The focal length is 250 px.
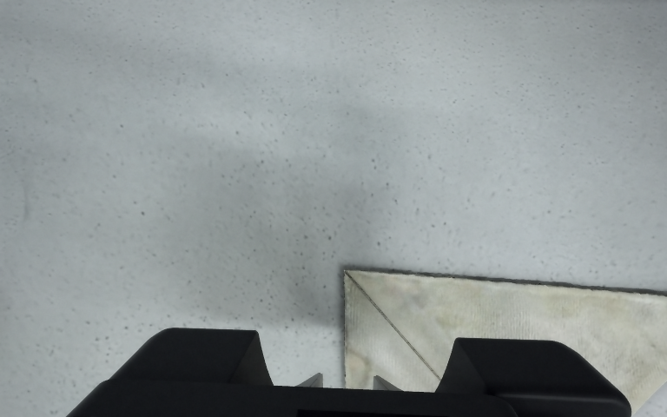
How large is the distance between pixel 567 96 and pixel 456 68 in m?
0.089

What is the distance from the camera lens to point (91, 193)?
182 millimetres

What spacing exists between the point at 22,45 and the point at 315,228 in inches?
10.50

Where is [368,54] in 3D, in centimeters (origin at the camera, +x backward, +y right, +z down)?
(-19.2, 2.7, -12.0)

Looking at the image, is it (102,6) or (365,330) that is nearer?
(365,330)

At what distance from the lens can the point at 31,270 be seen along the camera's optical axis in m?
0.178

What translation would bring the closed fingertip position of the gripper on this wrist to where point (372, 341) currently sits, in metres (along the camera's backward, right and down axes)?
(-0.035, 0.019, -0.003)

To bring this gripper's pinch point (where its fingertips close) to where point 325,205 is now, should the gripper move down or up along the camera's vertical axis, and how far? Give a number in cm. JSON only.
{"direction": "up", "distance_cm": 9.7}

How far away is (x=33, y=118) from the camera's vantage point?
0.610ft

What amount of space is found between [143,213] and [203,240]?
1.92 inches

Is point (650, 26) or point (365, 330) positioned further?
point (650, 26)

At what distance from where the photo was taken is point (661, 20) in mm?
197

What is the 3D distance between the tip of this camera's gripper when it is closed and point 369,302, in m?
0.050

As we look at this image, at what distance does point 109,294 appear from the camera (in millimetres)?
177

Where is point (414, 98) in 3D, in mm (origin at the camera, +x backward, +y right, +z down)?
(-190, 63, -85)

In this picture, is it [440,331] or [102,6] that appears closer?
[440,331]

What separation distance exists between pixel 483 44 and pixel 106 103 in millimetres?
294

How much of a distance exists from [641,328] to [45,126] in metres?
0.456

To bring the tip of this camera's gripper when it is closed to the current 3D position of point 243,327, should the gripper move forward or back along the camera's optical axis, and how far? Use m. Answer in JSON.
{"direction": "forward", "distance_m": 0.041}

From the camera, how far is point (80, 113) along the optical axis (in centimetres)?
18.7

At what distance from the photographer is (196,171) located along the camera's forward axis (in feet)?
0.604

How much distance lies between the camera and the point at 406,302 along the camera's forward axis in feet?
0.568

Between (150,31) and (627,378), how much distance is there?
430 millimetres

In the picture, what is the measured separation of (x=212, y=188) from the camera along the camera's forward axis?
183 mm

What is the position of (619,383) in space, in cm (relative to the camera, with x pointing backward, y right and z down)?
(-17.0, 19.7, 12.1)
